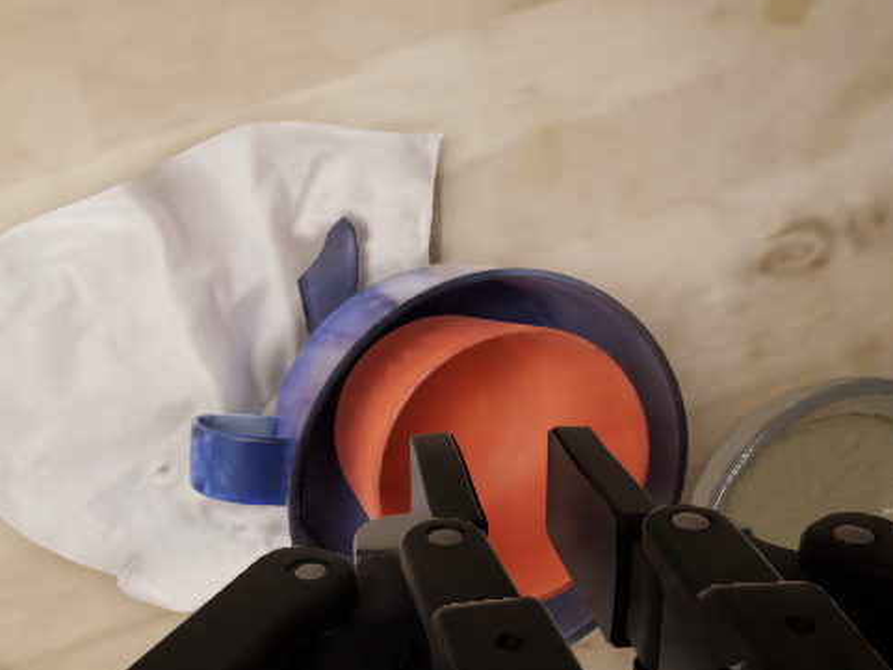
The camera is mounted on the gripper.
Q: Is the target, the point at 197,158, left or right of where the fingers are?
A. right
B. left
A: B. left
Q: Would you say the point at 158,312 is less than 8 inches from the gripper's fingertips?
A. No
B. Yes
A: B. Yes
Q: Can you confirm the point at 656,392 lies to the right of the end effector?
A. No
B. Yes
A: B. Yes
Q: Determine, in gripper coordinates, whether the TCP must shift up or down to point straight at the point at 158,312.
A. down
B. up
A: B. up
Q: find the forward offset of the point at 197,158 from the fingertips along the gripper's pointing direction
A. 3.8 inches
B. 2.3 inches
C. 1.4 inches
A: A. 3.8 inches
